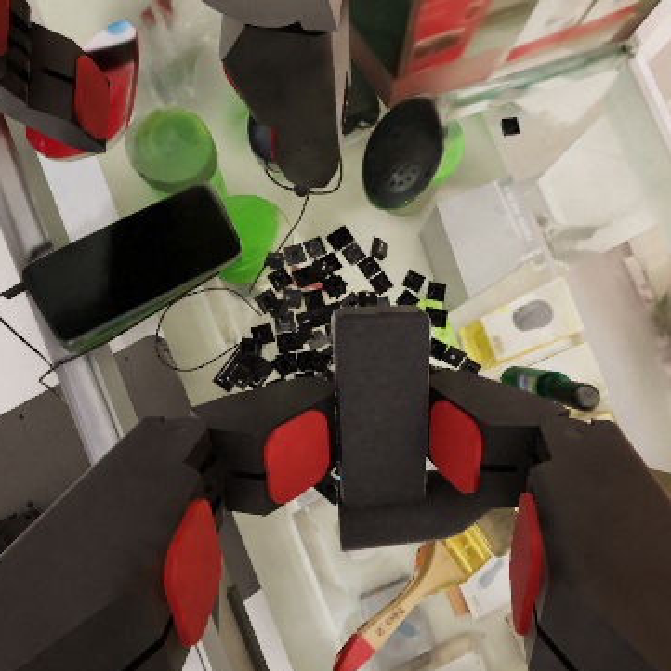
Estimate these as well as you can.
[request] How wide must the gripper open to fit around the black smartphone at (118,268), in mm? Use a full sentence.
[reply] The width across the black smartphone at (118,268) works out to 83 mm.
[request] Looking at this photo, what's the depth of the black smartphone at (118,268), in mm? Use a full sentence.
[reply] From where the picture was taken, the black smartphone at (118,268) is about 334 mm away.
